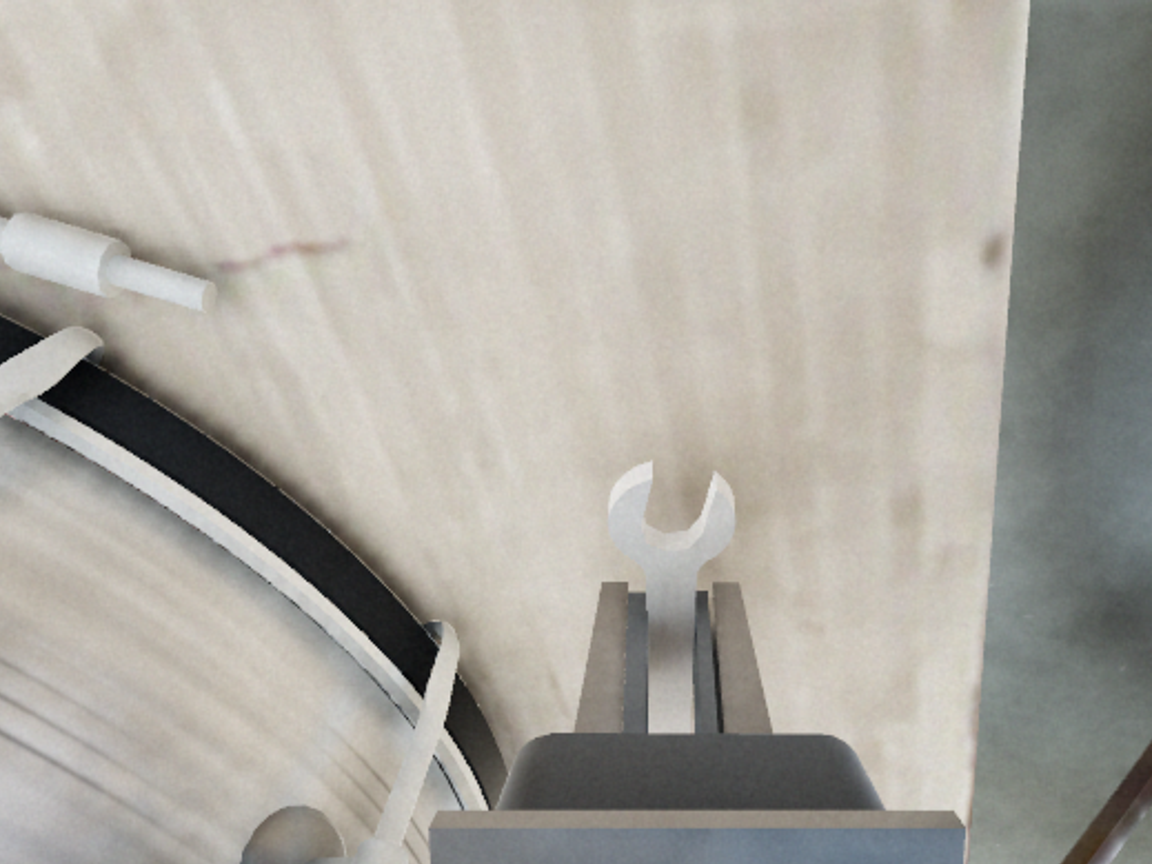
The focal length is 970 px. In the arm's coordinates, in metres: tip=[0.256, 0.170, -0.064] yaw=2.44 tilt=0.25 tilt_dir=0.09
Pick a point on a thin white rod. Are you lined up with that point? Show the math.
Thin white rod: pixel (100, 263)
Spot straight below the gripper: (696, 508)
Gap right in the picture: about -0.092 m
Gap up in the picture: about 0.042 m
Picture right, in the arm's axes = (cos(yaw), sin(yaw)) = (cos(2.44), sin(2.44)) = (-0.764, 0.645)
Picture up, in the arm's axes = (-sin(yaw), cos(yaw)) = (-0.645, -0.764)
Move = gap right * picture right + gap up * picture up = -0.092 * (-0.764, 0.645) + 0.042 * (-0.645, -0.764) = (0.043, -0.091) m
Goal = tip + move = (0.256, 0.170) + (0.043, -0.091) = (0.299, 0.079) m
Length of the move = sqrt(0.043^2 + (-0.091)^2) = 0.101 m
Lined up (within 0.02 m)? 0.101 >= 0.02, so no
